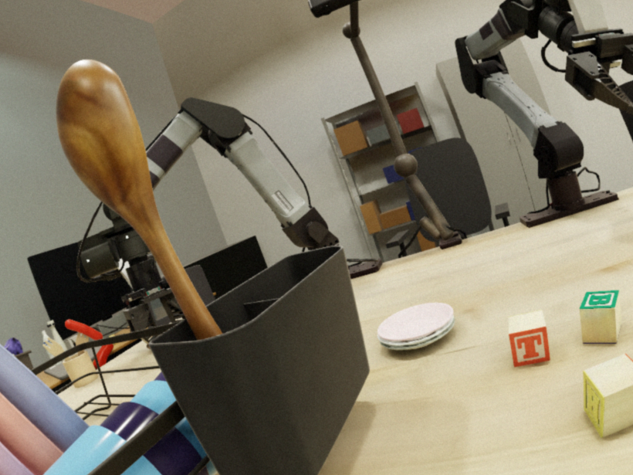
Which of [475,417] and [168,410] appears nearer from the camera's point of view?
[168,410]

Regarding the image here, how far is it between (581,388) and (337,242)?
1.875ft

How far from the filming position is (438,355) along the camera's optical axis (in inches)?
12.33

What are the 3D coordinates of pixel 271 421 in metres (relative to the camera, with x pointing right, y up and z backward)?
(-0.019, -0.078, -0.147)

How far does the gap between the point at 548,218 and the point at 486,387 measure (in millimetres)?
478

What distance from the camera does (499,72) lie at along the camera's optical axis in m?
0.68

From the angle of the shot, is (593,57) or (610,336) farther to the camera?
(593,57)

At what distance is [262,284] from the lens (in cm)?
24.7

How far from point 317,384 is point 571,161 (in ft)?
2.02

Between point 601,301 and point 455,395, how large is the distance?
0.13 metres

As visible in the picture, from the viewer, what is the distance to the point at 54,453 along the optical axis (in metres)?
0.15

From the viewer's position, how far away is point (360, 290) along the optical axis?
626 millimetres

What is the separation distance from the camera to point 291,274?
0.28m

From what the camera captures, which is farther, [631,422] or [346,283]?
[346,283]

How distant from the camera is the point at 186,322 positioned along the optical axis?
0.580ft

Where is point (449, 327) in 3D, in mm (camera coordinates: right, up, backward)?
(127, -83, -334)

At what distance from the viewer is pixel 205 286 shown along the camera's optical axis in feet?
6.57

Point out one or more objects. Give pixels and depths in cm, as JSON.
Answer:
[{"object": "black utensil holder", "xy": [299, 368], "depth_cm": 16.9}, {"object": "wooden block", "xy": [617, 403], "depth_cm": 13.6}, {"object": "brown wooden spoon", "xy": [86, 90], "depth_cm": 15.6}]
